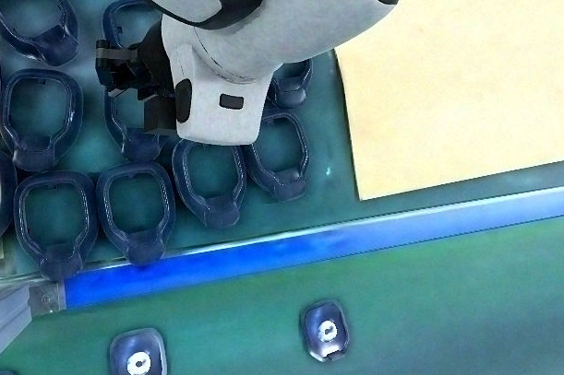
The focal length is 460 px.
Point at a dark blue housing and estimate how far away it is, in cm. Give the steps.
Location: (151, 146)
Opposite edges: (103, 113), (158, 155)
Size in the image = √((158 - 103)² + (155 - 113)²) = 69 px
Actual size ≈ 8.3 cm
Distance = focal length × actual size / size in the image = 460 × 8.3 / 69 = 55.3 cm
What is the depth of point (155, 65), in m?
0.383
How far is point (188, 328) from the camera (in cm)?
56.6
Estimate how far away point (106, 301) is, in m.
0.548
